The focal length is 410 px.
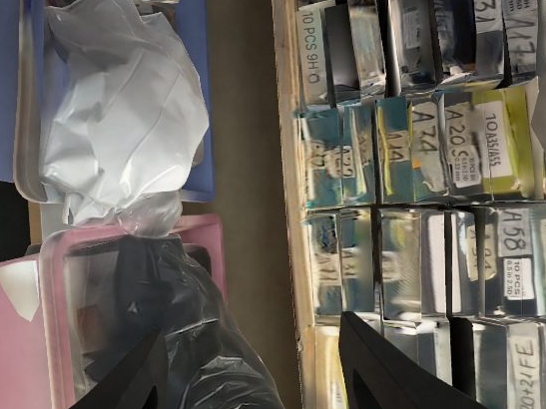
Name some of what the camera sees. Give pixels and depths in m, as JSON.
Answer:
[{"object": "white plastic bag", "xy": [93, 51], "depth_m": 0.349}]

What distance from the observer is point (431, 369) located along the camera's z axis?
1.230ft

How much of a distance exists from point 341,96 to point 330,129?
33 millimetres

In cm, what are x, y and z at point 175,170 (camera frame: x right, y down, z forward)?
(-9.2, -3.2, 37.8)

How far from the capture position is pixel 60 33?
34.5 centimetres

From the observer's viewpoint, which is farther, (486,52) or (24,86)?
(486,52)

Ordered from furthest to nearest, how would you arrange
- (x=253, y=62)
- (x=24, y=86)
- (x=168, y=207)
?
(x=253, y=62) → (x=168, y=207) → (x=24, y=86)

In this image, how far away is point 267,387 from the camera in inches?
15.57

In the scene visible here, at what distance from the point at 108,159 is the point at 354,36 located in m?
0.244

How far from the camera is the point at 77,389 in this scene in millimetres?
331

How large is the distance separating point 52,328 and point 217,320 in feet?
0.498

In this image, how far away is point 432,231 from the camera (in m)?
0.368

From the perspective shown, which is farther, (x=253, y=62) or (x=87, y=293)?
(x=253, y=62)

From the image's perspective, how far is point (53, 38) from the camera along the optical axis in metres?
0.338

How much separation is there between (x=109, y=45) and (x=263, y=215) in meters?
0.415

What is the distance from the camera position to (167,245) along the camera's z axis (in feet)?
1.405

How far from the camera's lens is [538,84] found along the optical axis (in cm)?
33.7

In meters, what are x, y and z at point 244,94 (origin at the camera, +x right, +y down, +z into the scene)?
(-0.052, -0.197, 0.723)
